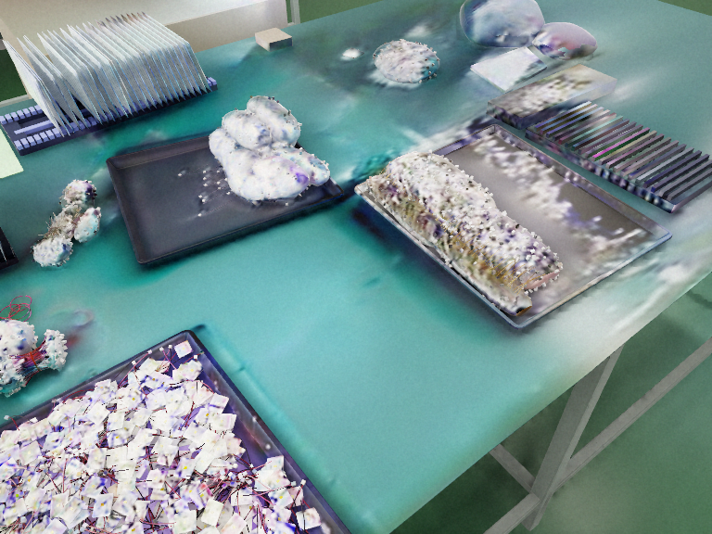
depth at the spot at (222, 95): 138 cm
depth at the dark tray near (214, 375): 76 cm
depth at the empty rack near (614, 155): 111 cm
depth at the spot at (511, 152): 117 cm
